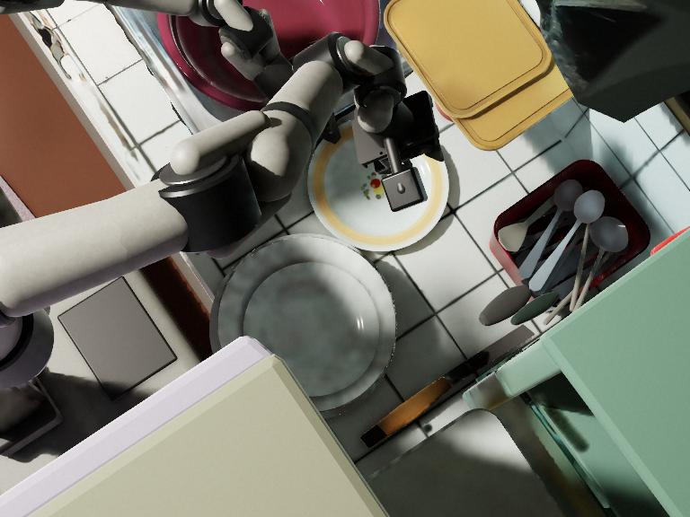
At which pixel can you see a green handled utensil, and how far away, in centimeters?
[557, 293], 155.3 centimeters

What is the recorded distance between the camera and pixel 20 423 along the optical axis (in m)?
2.084

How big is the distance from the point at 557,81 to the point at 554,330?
0.559 m

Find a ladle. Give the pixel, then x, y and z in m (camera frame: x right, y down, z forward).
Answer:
[613,236], at (0.383, -0.031, 1.638)

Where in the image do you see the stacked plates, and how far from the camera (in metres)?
(304, 246), 1.554 metres

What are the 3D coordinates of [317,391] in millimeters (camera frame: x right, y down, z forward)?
(-36, 175, 1506)

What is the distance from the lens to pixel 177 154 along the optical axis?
0.996m

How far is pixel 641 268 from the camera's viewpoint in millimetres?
1107

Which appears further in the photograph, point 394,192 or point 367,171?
point 367,171

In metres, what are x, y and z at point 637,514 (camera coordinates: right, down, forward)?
(0.334, 0.293, 1.308)

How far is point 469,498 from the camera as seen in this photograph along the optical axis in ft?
4.313

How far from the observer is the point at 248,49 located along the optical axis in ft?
4.969

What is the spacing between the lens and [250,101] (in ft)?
5.445

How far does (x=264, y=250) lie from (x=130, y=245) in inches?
22.35

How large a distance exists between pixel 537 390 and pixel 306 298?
0.362m

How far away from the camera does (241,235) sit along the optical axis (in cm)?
101.1

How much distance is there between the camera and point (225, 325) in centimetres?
151.7

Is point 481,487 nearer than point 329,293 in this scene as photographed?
Yes

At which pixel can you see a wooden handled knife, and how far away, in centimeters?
[392, 421], 155.4 centimeters

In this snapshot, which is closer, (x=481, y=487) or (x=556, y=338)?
(x=556, y=338)

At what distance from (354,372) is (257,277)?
18.2 cm
